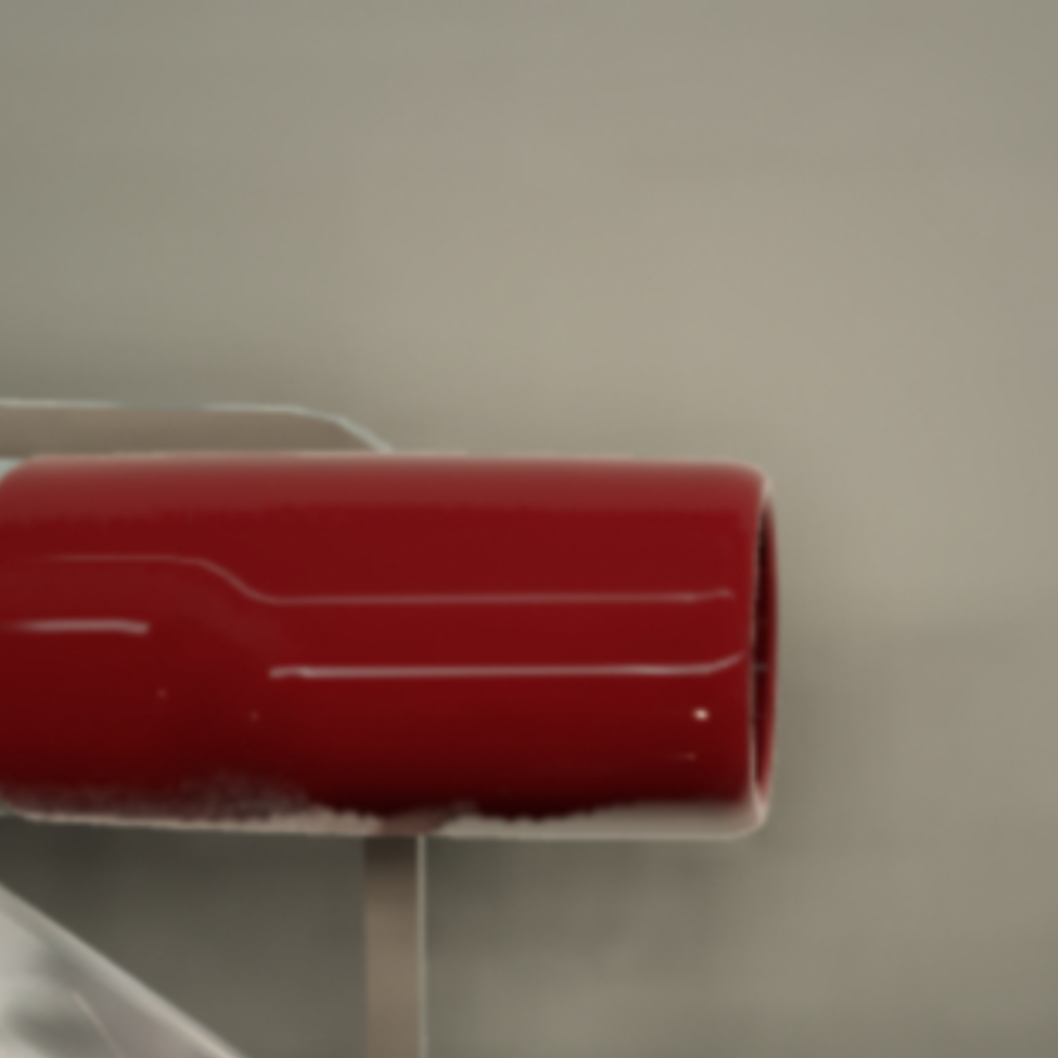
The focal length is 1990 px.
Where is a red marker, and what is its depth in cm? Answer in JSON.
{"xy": [220, 598], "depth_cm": 7.4}
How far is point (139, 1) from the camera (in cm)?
10.5
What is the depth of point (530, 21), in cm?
10.5
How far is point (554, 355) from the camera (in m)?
0.11
